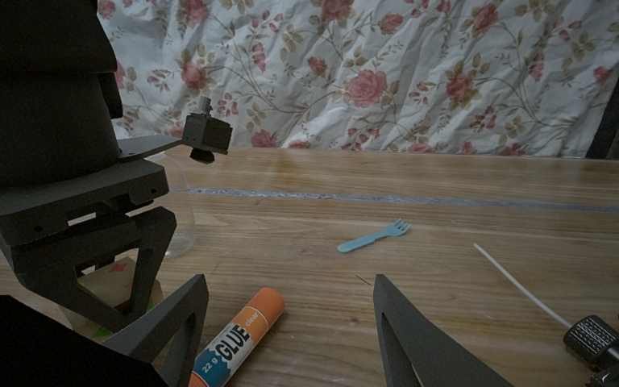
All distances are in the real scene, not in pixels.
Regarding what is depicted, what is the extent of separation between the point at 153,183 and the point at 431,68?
650 millimetres

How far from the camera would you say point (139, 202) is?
14.3 cm

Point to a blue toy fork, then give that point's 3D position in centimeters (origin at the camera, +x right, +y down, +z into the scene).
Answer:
[349,245], at (4.8, 6.2, 35.5)

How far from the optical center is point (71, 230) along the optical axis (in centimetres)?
13.9

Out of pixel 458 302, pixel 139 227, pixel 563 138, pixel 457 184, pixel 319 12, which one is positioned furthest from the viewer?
pixel 563 138

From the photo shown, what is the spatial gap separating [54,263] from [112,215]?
33 mm

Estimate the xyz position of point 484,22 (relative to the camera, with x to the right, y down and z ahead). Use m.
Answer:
(0.346, -0.338, 0.587)

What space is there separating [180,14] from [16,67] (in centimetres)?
61.9

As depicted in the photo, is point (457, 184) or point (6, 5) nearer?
point (6, 5)

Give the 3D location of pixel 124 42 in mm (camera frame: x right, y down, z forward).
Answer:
(-401, -327, 644)

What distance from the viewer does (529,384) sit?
8.24 inches

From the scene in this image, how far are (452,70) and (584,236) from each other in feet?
1.324

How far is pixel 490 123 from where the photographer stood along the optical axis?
0.665 meters

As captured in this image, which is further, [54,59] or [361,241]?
[361,241]

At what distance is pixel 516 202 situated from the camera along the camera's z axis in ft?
1.515

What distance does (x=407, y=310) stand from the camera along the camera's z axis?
94 mm

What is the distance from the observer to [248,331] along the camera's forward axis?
0.222 metres

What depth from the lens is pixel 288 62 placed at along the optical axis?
64.7 centimetres
